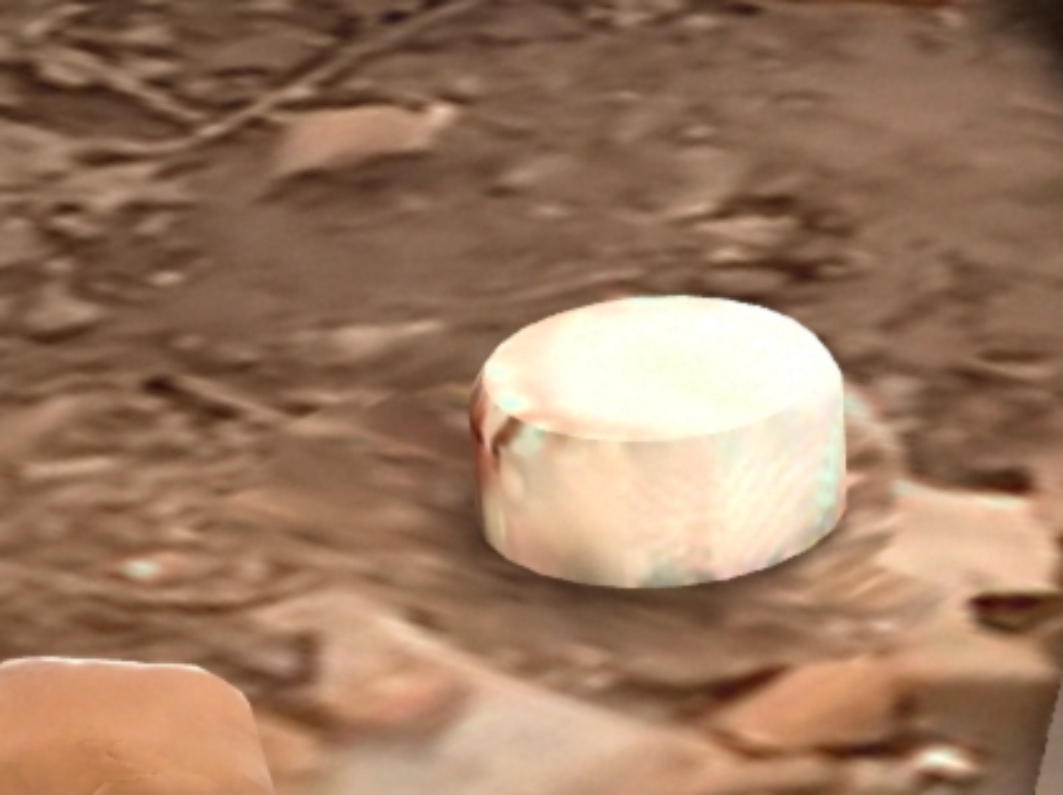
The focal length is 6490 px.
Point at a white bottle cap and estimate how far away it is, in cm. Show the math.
Location: (640, 387)
Edges: (472, 454), (843, 429)
Apparent size = √((843 − 472)² + (454 − 429)²) = 372 px
Physical size ≈ 3.5 cm
Depth = focal length × physical size / apparent size = 6490 × 3.5 / 372 = 61.1 cm
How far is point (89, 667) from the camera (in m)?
0.57
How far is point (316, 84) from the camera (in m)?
0.71
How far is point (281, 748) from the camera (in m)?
0.57
